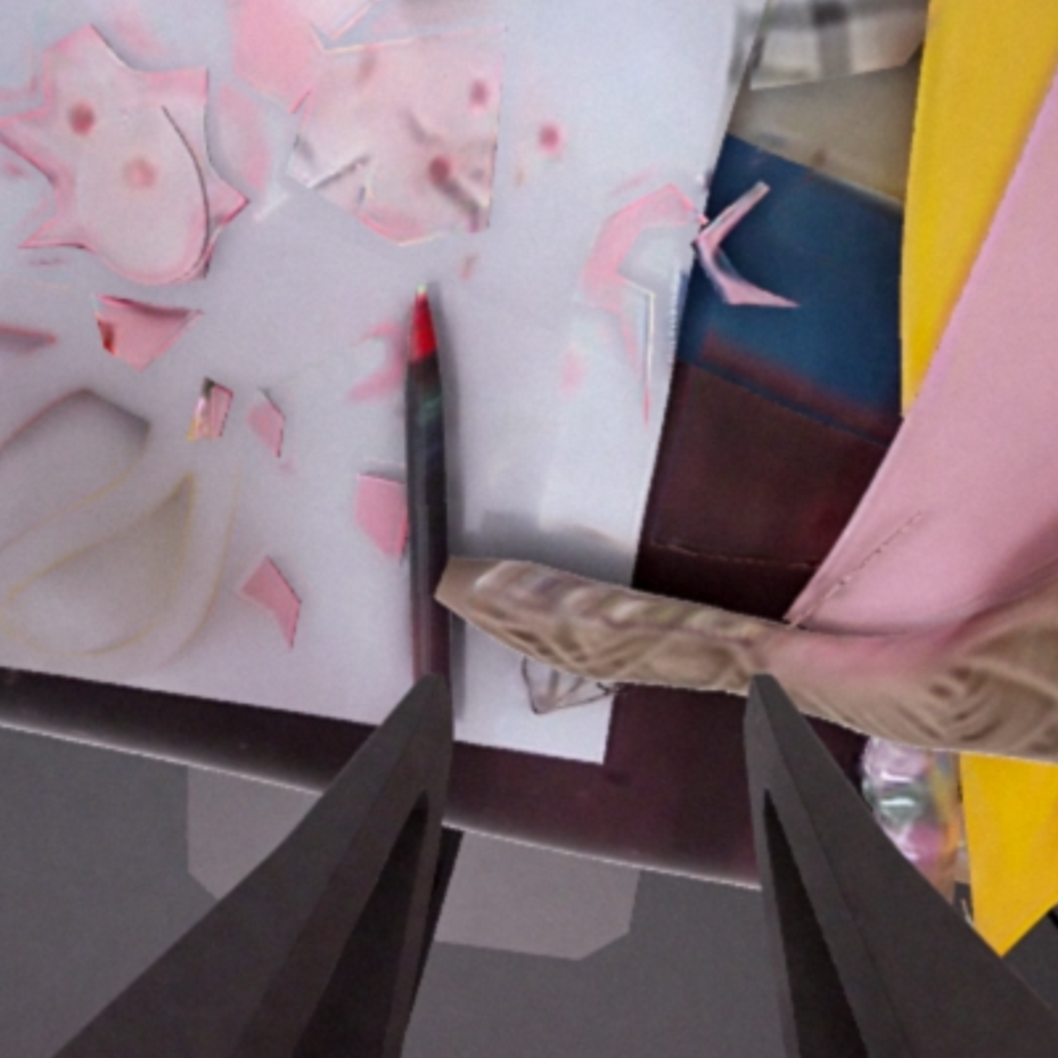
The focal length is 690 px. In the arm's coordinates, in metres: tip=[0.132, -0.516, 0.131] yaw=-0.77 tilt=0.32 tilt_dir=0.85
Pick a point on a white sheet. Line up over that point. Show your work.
White sheet: at (628, 109)
Going straight down, the gripper lands at: (615, 482)
Gap right in the picture ≈ 0.002 m
Gap up in the picture ≈ 0.104 m
Picture right, in the arm's axes = (cos(yaw), sin(yaw)) = (cos(-0.77), sin(-0.77)) = (0.718, -0.696)
Picture up, in the arm's axes = (-sin(yaw), cos(yaw)) = (0.696, 0.718)
Move = gap right × picture right + gap up × picture up = 0.002 × (0.718, -0.696) + 0.104 × (0.696, 0.718) = (0.074, 0.073) m
Goal = tip + move = (0.132, -0.516) + (0.074, 0.073) = (0.206, -0.443) m
Length of the move = √(0.074² + 0.073²) = 0.104 m
Already lined up (within 0.02 m)? 0.104 ≥ 0.02, so no
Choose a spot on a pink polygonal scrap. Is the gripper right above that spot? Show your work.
Pink polygonal scrap: at (284, 56)
Going straight down, the gripper lands at: (615, 482)
Gap right in the picture ≈ -0.089 m
Gap up in the picture ≈ 0.117 m
Picture right, in the arm's axes = (cos(yaw), sin(yaw)) = (cos(-0.77), sin(-0.77)) = (0.718, -0.696)
Picture up, in the arm's axes = (-sin(yaw), cos(yaw)) = (0.696, 0.718)
Move = gap right × picture right + gap up × picture up = -0.089 × (0.718, -0.696) + 0.117 × (0.696, 0.718) = (0.018, 0.146) m
Goal = tip + move = (0.132, -0.516) + (0.018, 0.146) = (0.150, -0.370) m
Length of the move = √(0.018² + 0.146²) = 0.147 m
Lined up (within 0.02 m)? 0.147 ≥ 0.02, so no
